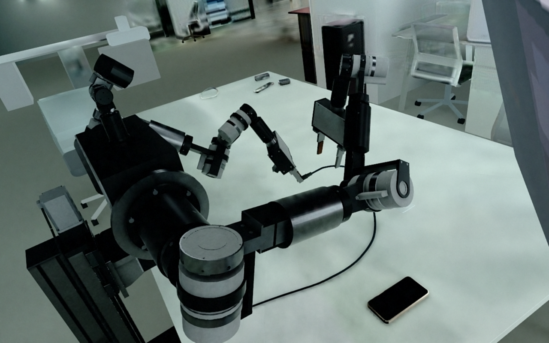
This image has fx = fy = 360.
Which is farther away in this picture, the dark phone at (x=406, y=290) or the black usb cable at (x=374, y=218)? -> the black usb cable
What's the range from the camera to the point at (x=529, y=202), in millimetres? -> 1163 mm
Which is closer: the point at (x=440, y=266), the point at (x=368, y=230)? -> the point at (x=440, y=266)
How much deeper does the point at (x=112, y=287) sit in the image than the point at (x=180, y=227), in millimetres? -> 269 mm
